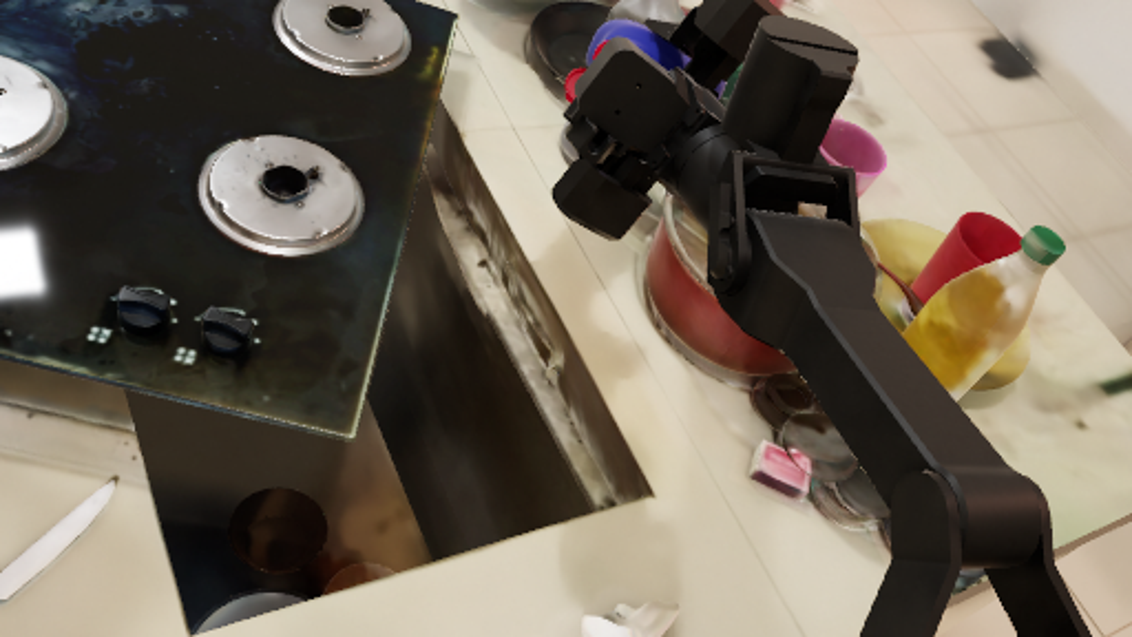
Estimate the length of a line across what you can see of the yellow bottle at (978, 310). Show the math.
True size ≈ 7.3 cm
Edges: (949, 281), (1012, 343)
Size in pixels = √((1012 − 949)² + (343 − 281)²) = 88 px
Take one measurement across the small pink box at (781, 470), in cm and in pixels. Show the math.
True size ≈ 5.4 cm
Edges: (754, 456), (809, 484)
Size in pixels = √((809 − 754)² + (484 − 456)²) = 62 px
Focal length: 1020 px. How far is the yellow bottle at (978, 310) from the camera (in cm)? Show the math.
Depth = focal length × true size ÷ size in pixels = 1020 × 7.3 ÷ 88 = 84.6 cm
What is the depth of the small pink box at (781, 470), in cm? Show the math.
Depth = focal length × true size ÷ size in pixels = 1020 × 5.4 ÷ 62 = 88.8 cm
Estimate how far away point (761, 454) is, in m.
0.907
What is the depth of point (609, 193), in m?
0.674
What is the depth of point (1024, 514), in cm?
38.9
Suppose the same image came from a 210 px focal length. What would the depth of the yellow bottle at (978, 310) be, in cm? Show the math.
Depth = focal length × true size ÷ size in pixels = 210 × 7.3 ÷ 88 = 17.4 cm
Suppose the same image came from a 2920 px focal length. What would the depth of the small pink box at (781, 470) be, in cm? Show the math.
Depth = focal length × true size ÷ size in pixels = 2920 × 5.4 ÷ 62 = 254.3 cm
